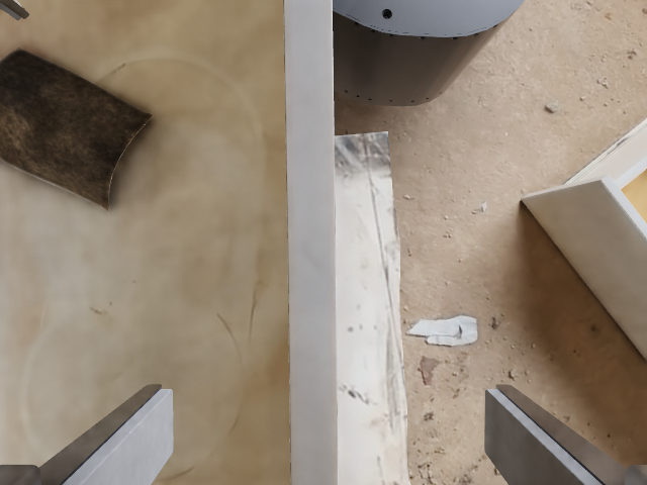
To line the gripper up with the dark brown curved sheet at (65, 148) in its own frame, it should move 21.4 cm to the left and 11.9 cm up.
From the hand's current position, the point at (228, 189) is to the left.
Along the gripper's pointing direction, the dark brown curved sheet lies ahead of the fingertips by 23.6 cm.
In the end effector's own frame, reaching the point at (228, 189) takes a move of 8.5 cm to the left, 8.8 cm up and 26.1 cm forward.
